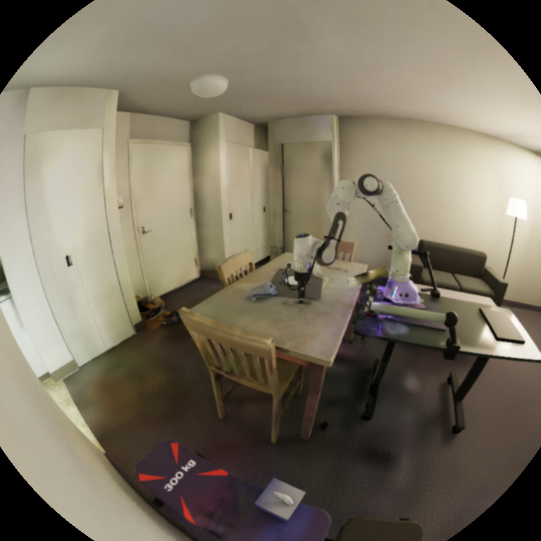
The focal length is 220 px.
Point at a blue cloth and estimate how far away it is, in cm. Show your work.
Pixel: (268, 287)
Edges: (248, 297), (275, 287)
Span in pixels = √((275 − 248)² + (297 − 287)²) = 29 px
True span ≈ 17.2 cm
Distance = focal length × true span / span in pixels = 220 × 17.2 / 29 = 130.5 cm
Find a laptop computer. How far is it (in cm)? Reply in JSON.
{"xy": [499, 323], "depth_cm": 78.1}
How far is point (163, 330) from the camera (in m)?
2.138
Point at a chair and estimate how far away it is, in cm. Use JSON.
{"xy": [261, 359], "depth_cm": 118.5}
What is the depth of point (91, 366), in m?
1.472
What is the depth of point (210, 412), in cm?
126.0
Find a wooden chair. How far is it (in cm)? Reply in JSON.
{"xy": [233, 261], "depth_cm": 153.4}
